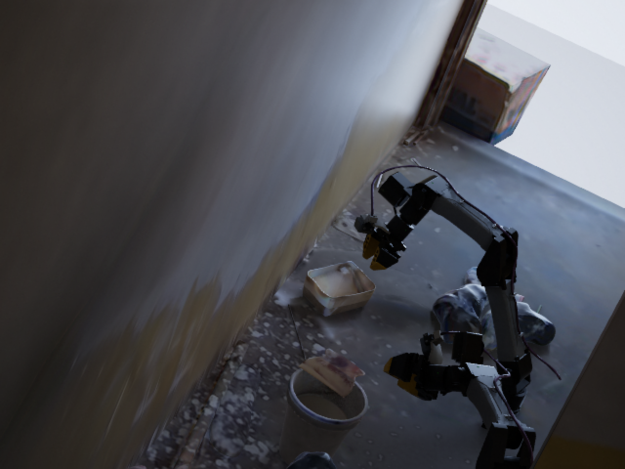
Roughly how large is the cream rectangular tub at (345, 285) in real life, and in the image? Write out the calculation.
Real size ≈ 18.2 cm
Edges: (304, 296), (370, 280)
Apparent size = √((370 - 304)² + (296 - 280)²) = 68 px
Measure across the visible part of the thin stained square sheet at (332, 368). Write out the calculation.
Real size ≈ 11.2 cm
Edges: (314, 356), (354, 384)
Apparent size = √((354 - 314)² + (384 - 356)²) = 49 px
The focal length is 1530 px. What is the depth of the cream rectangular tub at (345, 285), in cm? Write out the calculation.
Depth = focal length × real size / apparent size = 1530 × 18.2 / 68 = 409.5 cm
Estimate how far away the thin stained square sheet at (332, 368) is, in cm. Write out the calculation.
Depth = focal length × real size / apparent size = 1530 × 11.2 / 49 = 349.7 cm
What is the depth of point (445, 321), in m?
4.004
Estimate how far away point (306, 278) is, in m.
3.940
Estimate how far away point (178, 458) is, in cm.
330.5
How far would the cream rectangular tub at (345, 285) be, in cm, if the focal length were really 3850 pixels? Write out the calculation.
Depth = focal length × real size / apparent size = 3850 × 18.2 / 68 = 1030.4 cm
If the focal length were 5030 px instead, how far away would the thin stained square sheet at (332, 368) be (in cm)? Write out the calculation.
Depth = focal length × real size / apparent size = 5030 × 11.2 / 49 = 1149.7 cm
